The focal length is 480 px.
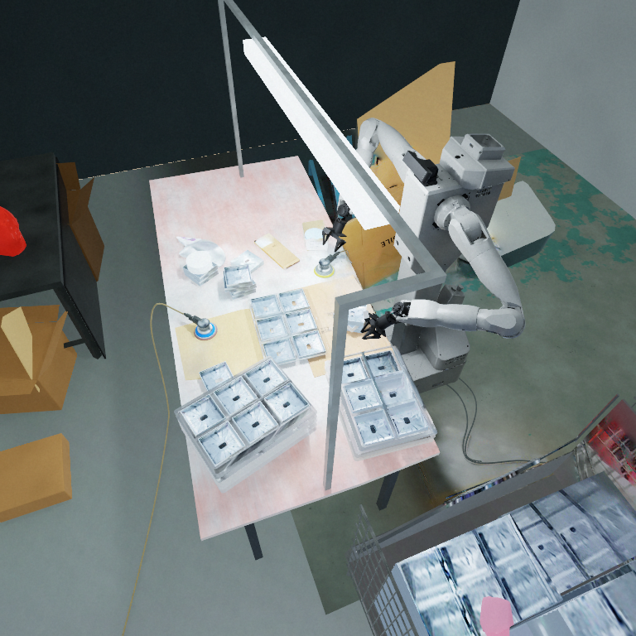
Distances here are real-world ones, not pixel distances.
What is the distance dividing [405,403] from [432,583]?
0.68 metres

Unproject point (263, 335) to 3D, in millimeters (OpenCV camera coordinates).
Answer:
(-267, 87, 2361)

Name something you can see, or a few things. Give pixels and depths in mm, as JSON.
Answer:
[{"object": "box", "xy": [368, 390], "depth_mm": 2091}]

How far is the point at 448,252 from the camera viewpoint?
226.8 centimetres

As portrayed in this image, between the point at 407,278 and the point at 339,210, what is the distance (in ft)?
4.78

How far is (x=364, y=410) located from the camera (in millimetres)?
2015

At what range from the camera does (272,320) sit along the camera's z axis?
7.950 feet

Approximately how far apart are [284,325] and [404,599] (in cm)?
126.4

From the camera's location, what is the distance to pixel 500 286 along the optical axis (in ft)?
6.08

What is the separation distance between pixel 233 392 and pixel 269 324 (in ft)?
1.68

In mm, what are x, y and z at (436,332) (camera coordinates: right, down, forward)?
(677, 83, 2758)

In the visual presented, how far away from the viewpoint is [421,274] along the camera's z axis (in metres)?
1.11

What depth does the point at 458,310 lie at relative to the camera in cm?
191.6

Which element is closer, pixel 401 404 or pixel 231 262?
pixel 401 404

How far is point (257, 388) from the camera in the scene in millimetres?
2004

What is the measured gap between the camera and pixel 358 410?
199.8cm

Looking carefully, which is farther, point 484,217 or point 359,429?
point 484,217

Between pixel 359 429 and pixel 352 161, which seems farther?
pixel 359 429
